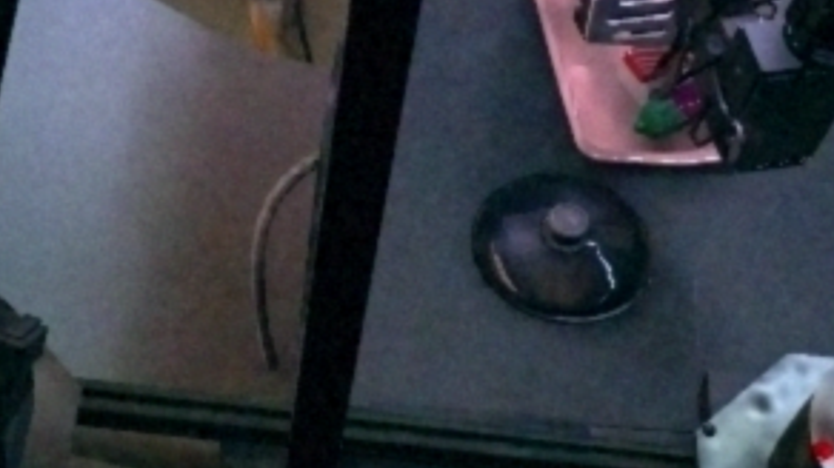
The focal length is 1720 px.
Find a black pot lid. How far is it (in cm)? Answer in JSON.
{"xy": [564, 241], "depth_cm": 107.9}
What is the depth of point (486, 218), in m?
1.101
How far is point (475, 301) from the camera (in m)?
1.068
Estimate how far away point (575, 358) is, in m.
1.050
